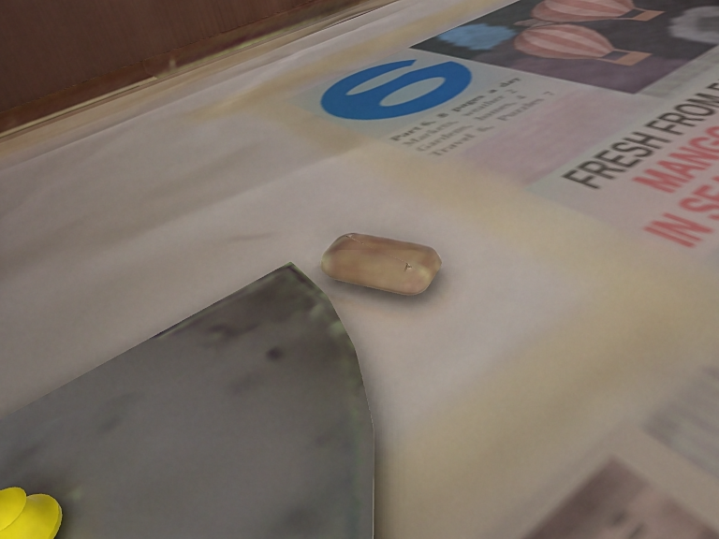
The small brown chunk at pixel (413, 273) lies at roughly 13.6 cm from the camera.
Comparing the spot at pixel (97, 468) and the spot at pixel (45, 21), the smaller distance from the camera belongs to the spot at pixel (97, 468).
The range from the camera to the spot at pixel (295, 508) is 9.3 cm.
